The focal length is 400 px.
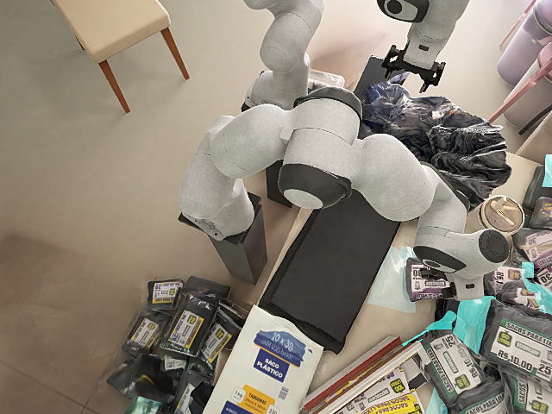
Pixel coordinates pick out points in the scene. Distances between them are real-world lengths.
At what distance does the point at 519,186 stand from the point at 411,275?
492 millimetres

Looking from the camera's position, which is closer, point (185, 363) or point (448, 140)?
point (448, 140)

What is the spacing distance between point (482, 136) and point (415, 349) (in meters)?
0.601

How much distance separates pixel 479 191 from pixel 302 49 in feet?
1.935

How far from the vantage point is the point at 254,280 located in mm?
1851

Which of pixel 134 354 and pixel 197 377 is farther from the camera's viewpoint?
pixel 134 354

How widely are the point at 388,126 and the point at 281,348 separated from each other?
0.678 meters

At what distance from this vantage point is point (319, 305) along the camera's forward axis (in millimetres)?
1128

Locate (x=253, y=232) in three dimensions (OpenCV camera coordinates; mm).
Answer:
(-75, 84, 1310)

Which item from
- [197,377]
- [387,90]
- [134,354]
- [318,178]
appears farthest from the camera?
[134,354]

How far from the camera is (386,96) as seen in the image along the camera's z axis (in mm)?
1178

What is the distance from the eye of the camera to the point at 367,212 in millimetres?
1225

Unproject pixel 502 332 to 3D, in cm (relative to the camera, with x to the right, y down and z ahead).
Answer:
(58.5, 32.4, 102.9)

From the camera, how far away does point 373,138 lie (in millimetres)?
643

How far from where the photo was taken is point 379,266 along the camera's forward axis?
3.856ft

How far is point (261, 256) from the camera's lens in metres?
1.742

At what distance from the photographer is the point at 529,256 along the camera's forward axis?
1.134 metres

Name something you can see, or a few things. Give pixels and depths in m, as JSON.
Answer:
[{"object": "trash bag pack", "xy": [188, 335], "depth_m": 1.667}]
